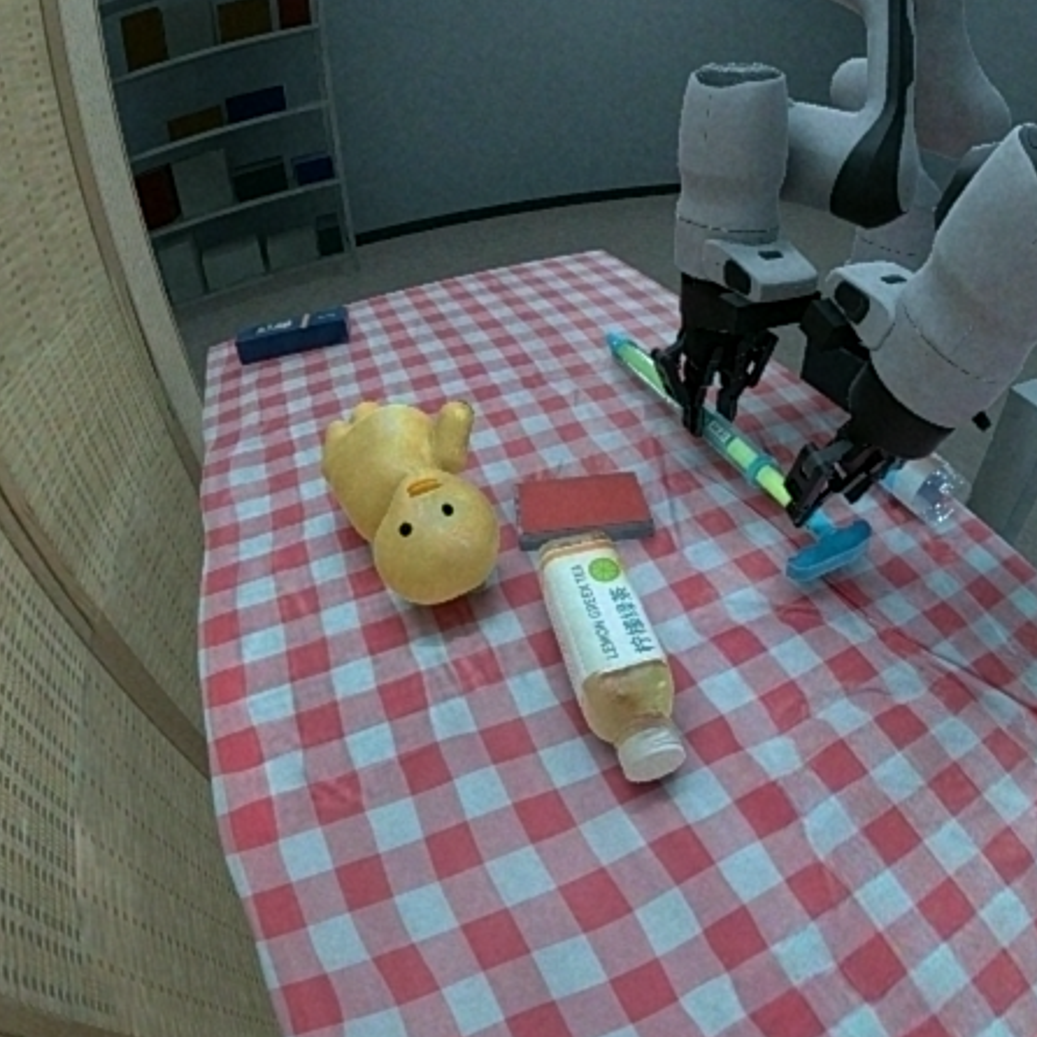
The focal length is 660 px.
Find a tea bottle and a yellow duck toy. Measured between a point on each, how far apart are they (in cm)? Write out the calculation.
Tea bottle: pixel (596, 628), depth ~ 42.6 cm
Yellow duck toy: pixel (412, 459), depth ~ 50.2 cm
Difference across the image ~ 19.0 cm
Depth difference = 50.2 - 42.6 = 7.6 cm
Distance = sqrt(difference across the image**2 + depth difference**2) = sqrt(19.0**2 + 7.6**2) = 20.5 cm
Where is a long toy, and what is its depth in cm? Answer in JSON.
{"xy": [845, 540], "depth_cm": 51.2}
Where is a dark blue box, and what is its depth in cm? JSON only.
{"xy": [305, 335], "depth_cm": 84.2}
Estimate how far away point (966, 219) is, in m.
0.27
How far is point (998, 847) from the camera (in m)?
0.35
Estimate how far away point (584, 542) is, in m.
0.48
